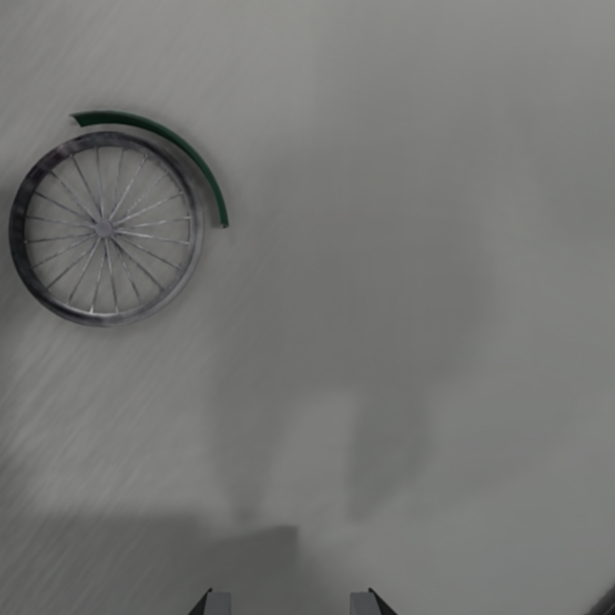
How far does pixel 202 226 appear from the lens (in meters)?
0.133

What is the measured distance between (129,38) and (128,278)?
3.27 inches

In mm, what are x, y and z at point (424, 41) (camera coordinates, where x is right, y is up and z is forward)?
(39, 93, 145)

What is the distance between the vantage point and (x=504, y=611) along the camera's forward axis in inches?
6.09

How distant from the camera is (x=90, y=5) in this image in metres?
0.130

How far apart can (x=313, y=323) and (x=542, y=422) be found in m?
0.089

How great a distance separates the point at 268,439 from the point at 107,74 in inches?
5.50

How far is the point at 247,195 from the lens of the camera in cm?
13.9

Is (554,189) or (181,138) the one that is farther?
(554,189)

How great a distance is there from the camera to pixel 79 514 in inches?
5.31

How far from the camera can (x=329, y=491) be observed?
14.6 centimetres

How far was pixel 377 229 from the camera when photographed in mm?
145

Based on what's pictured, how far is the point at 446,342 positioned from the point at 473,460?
4.3 centimetres

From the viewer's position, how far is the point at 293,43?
0.139 meters

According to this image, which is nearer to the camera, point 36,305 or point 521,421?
point 36,305

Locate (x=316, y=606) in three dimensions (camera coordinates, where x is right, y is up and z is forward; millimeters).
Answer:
(2, -107, 146)
